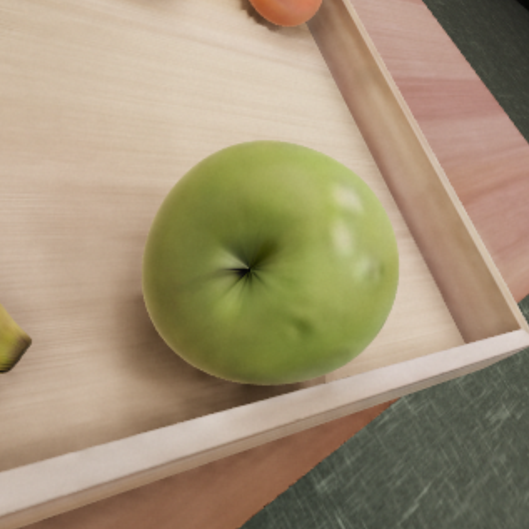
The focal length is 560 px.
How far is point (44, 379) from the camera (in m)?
0.162
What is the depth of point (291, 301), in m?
0.150
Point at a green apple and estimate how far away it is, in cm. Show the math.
Pixel: (267, 252)
Edge pixels: (141, 262), (398, 262)
Size in the image = 398 − 141 = 257 px
Real size ≈ 7.5 cm
Depth = focal length × real size / size in the image = 560 × 7.5 / 257 = 16.3 cm
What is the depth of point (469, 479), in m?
0.945
